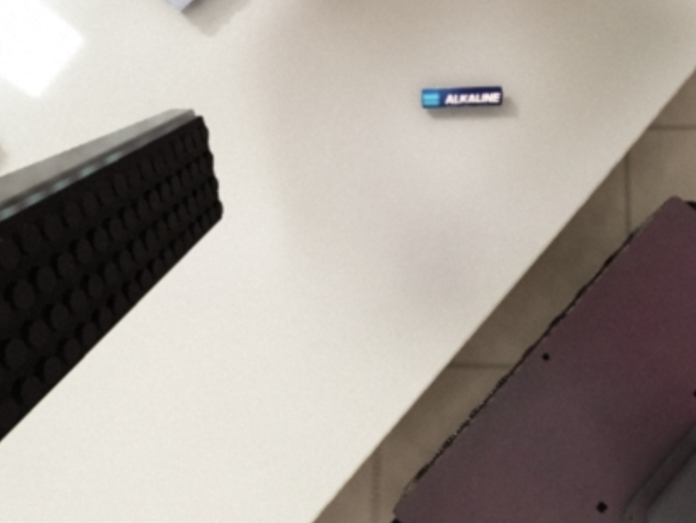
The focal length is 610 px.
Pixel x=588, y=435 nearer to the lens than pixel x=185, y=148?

No.

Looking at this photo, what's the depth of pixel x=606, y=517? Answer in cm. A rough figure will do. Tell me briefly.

68 centimetres or so.

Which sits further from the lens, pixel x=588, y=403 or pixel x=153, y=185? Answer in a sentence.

Pixel x=588, y=403 is further.

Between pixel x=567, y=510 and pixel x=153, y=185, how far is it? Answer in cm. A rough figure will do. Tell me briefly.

Around 74 centimetres.

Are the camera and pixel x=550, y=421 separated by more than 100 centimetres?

No.

